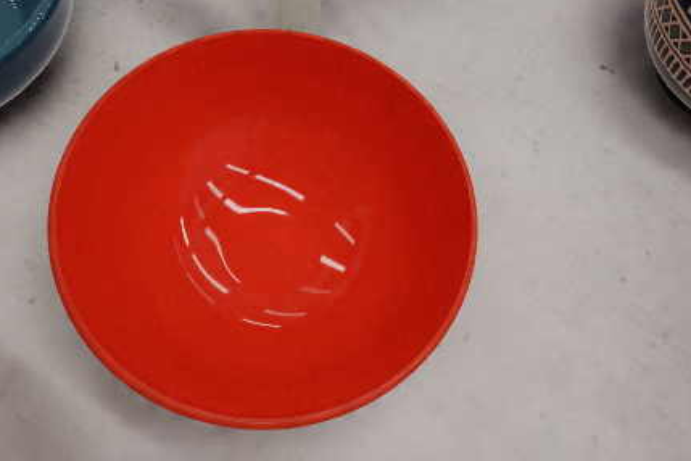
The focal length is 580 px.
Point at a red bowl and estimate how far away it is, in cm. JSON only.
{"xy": [240, 165], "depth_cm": 20.4}
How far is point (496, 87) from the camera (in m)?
0.261
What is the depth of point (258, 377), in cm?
16.3
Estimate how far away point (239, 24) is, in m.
0.252
